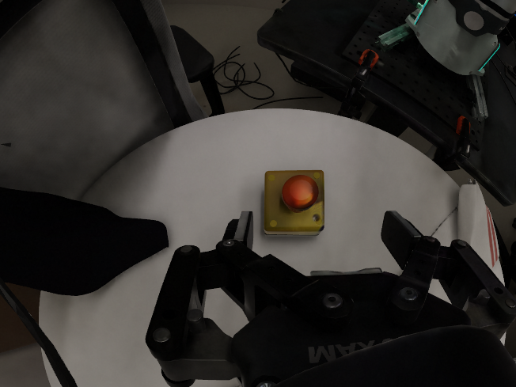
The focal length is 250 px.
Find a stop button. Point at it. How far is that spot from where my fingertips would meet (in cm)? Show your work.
Where the fingertips would meet: at (317, 216), depth ≈ 16.8 cm
Stop button: at (287, 195), depth ≈ 26.3 cm
Forward = object depth - fingertip depth = 26.3 - 16.8 = 9.5 cm
Right of the fingertips ≈ -1.0 cm
Down from the fingertips ≈ -1.4 cm
Total distance = √(forward² + right² + down²) = √(9.5² + (-1.0)² + (-1.4)²) = 9.7 cm
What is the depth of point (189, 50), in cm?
54.3
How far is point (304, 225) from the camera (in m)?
0.285
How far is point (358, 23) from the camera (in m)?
0.405
